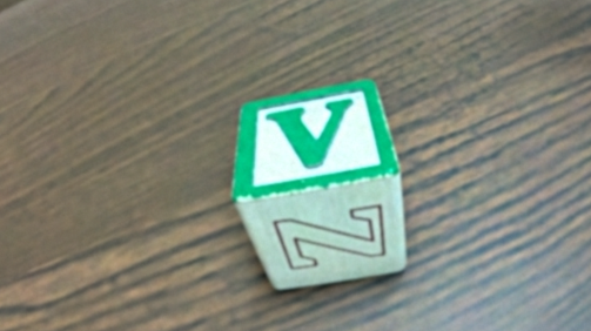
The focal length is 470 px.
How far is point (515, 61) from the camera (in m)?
0.138
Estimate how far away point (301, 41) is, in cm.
18.2
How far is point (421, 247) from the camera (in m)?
0.098
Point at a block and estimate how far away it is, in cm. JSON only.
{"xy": [302, 159], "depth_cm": 8.3}
